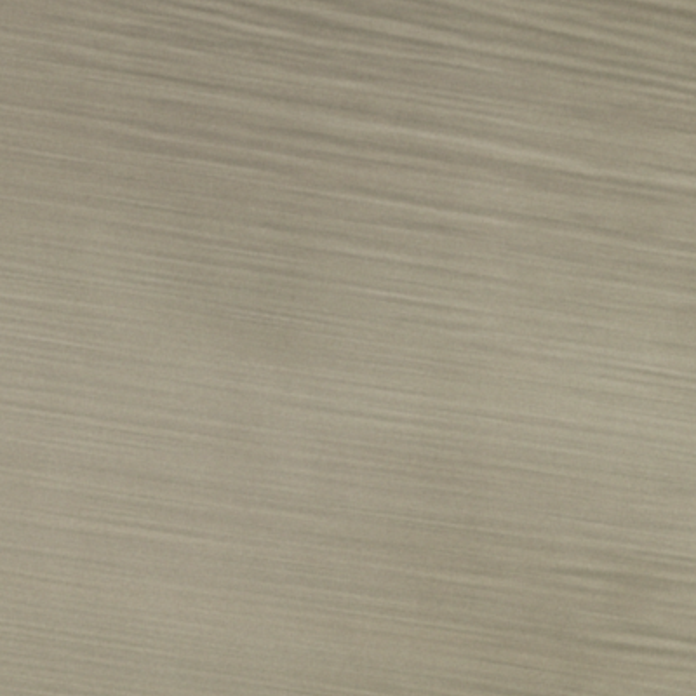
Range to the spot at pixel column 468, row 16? 0.253 metres
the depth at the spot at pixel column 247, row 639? 0.281 metres
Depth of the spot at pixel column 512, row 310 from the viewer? 0.262 metres
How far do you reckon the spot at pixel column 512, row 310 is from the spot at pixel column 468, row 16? 0.075 metres
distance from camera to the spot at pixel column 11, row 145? 0.269 metres
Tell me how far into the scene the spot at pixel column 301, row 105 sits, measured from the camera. 0.260 metres
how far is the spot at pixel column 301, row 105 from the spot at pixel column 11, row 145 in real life 0.074 metres
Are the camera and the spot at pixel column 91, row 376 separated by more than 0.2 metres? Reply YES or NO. YES
